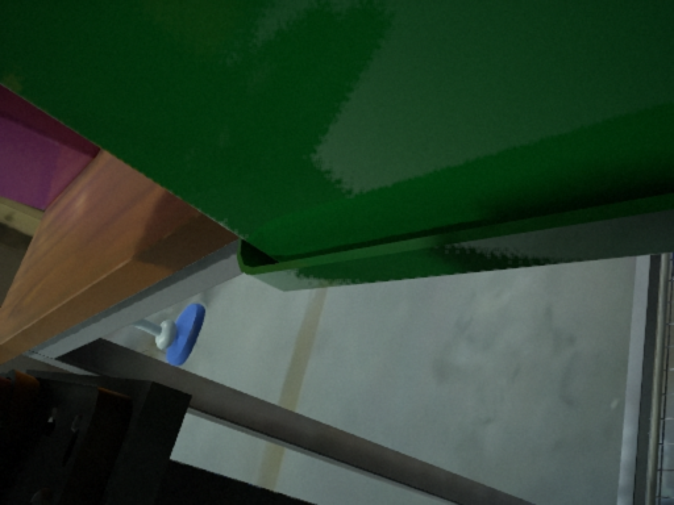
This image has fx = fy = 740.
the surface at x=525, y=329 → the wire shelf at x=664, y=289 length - 42.1 cm.
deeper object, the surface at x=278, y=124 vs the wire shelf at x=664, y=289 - The wire shelf at x=664, y=289.
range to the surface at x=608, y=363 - 123.1 cm.
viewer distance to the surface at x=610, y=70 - 6.6 cm.
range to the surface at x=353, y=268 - 12.2 cm.
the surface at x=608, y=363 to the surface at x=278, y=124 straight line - 123.6 cm.
